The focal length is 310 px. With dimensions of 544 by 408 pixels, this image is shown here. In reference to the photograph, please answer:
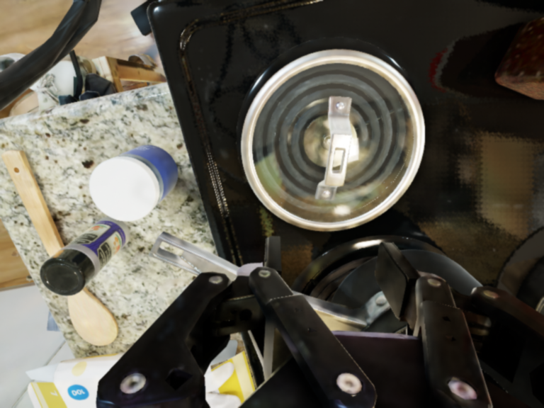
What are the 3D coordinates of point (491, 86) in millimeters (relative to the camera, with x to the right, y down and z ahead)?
(213, -114, 305)

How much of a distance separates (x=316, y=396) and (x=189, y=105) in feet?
0.931

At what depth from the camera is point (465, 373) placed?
0.075 meters

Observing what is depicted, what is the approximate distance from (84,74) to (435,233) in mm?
748

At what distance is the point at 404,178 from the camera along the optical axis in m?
0.315

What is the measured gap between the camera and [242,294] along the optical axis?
0.118m

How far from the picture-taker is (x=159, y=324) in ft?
0.298

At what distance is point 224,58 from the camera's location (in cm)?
29.5

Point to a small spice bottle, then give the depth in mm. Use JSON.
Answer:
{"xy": [112, 230], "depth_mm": 382}

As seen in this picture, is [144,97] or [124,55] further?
[124,55]

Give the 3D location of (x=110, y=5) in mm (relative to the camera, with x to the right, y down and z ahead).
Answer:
(-546, -671, 1059)

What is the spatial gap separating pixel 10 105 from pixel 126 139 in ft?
1.845

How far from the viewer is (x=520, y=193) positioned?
0.342 metres

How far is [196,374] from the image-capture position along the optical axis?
7.5 cm

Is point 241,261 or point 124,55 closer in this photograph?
point 241,261

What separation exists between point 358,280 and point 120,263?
1.035 ft

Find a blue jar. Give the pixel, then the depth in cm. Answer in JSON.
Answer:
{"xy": [159, 161], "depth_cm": 34.3}

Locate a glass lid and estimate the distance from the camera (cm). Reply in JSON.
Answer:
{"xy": [312, 127], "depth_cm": 29.0}

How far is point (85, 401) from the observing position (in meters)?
0.451

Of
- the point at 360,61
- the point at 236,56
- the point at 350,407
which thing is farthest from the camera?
the point at 236,56
